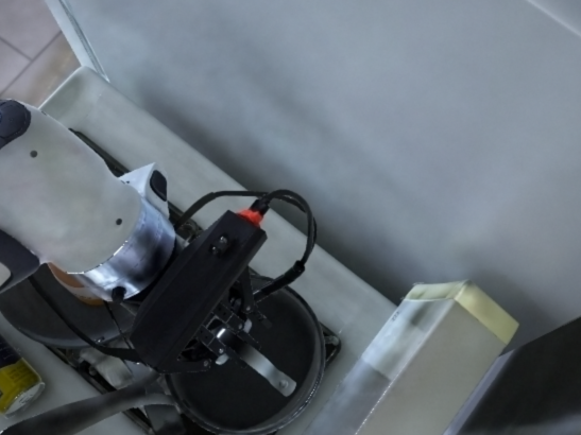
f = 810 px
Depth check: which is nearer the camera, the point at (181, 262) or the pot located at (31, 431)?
The point at (181, 262).
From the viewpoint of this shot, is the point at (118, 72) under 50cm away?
No.
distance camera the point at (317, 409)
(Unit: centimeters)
Maybe 94cm.
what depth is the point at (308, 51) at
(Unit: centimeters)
Roughly 62cm from the viewpoint.
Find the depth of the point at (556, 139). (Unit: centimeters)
That's 47cm.
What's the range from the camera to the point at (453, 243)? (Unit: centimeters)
Estimated at 75cm.
